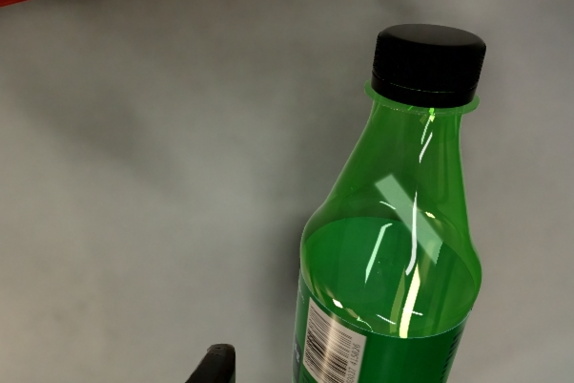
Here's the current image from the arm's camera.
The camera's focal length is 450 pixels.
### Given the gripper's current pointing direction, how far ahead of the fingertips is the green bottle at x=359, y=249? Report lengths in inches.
Approximately 1.1 in.

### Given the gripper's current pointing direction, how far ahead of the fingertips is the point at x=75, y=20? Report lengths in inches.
Approximately 2.3 in.

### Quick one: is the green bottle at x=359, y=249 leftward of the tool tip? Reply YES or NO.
YES

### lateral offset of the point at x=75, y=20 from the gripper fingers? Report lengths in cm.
That's 10.9 cm left.

